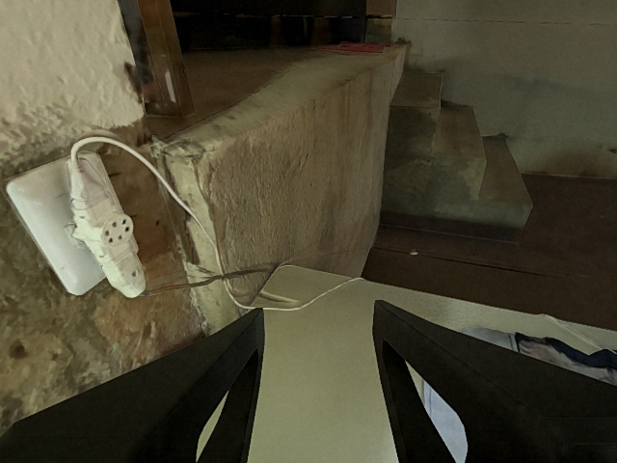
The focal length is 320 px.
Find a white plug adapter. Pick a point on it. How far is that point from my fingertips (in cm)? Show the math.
Where the fingertips would meet: at (318, 319), depth: about 11.3 cm
White plug adapter: at (99, 204), depth: about 27.6 cm
Forward = object depth - fingertip depth = 27.6 - 11.3 = 16.3 cm
Right of the fingertips: about -18.6 cm
Down from the fingertips: about -5.5 cm
Straight-line distance = sqrt(forward^2 + right^2 + down^2) = sqrt(16.3^2 + (-18.6)^2 + (-5.5)^2) = 25.3 cm
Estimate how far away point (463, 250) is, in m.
1.881
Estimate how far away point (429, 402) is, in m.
0.372
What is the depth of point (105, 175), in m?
0.303
